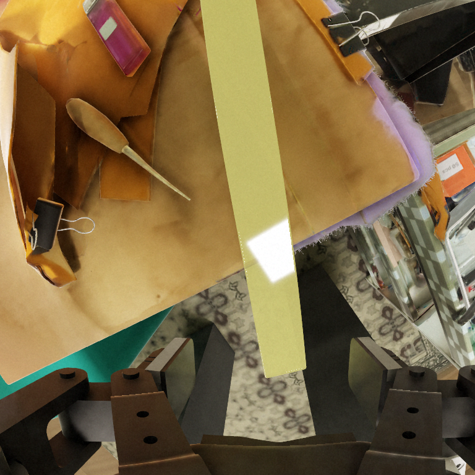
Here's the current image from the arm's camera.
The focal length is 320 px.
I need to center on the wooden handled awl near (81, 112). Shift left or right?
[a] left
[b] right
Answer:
a
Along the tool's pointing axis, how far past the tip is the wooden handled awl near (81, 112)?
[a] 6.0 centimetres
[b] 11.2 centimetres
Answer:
a
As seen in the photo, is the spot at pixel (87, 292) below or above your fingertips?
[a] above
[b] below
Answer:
a
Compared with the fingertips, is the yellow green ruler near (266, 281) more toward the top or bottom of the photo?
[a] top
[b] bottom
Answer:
a
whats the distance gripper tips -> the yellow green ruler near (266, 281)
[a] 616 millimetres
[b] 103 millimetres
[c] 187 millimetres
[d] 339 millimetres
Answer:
b
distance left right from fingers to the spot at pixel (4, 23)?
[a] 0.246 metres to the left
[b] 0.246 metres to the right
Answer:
a
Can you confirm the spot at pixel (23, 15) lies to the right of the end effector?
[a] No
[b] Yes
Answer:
a
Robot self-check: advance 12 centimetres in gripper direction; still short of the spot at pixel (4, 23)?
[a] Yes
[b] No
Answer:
b
